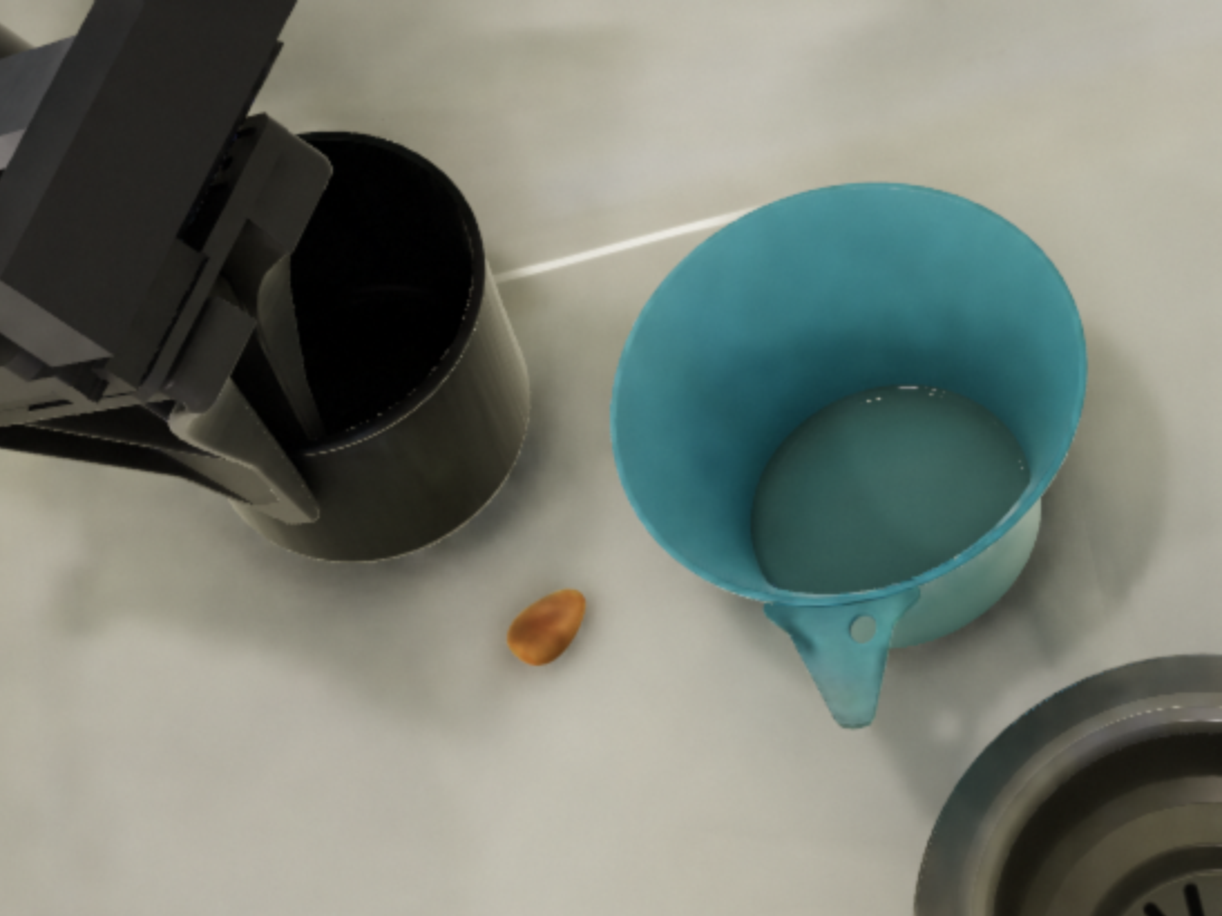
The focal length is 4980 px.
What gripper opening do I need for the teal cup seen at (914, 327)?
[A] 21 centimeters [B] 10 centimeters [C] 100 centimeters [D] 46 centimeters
[B]
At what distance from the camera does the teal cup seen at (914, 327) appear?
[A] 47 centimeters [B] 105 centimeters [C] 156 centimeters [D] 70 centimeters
[B]
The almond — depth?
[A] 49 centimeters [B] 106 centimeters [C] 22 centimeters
[B]
